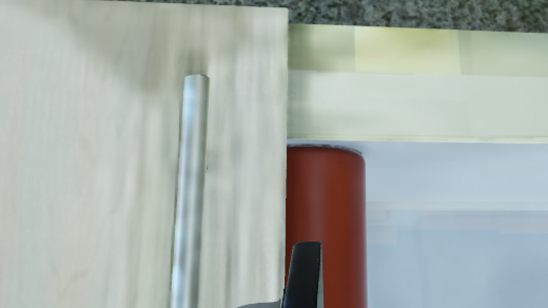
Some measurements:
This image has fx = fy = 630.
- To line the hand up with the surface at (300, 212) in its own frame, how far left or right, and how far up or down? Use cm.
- 5.2 cm left, 4.9 cm down.
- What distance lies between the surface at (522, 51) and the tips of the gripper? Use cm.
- 23.2 cm.
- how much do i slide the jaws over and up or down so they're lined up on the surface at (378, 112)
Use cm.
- 1.0 cm left, 0.1 cm up.
